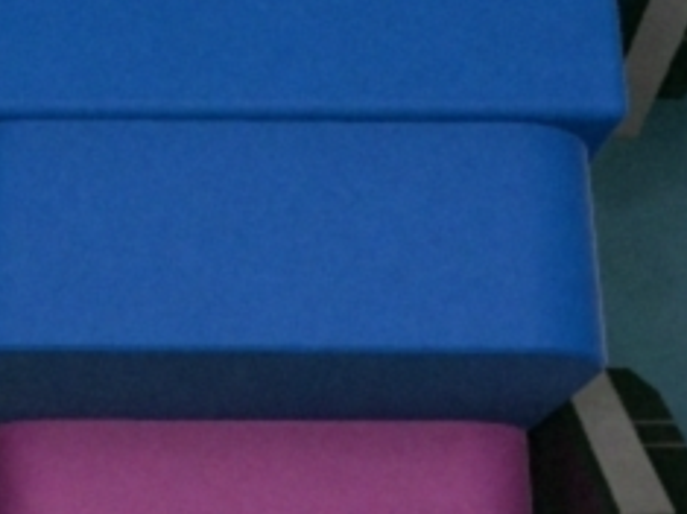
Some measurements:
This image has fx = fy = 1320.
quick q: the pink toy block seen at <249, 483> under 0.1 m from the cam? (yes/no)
No.
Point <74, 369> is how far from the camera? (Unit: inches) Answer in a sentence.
The depth of point <74, 369> is 4.4 in.
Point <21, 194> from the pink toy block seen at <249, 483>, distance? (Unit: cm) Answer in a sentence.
A string stretched from point <21, 194> to the pink toy block seen at <249, 483> would measure 4.2 cm.
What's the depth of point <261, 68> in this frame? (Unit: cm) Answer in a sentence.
The range from the camera to point <261, 68> is 11.3 cm.
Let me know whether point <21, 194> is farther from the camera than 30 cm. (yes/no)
No.
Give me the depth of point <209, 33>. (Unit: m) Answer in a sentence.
The z-distance from the camera to point <209, 33> is 0.114 m.
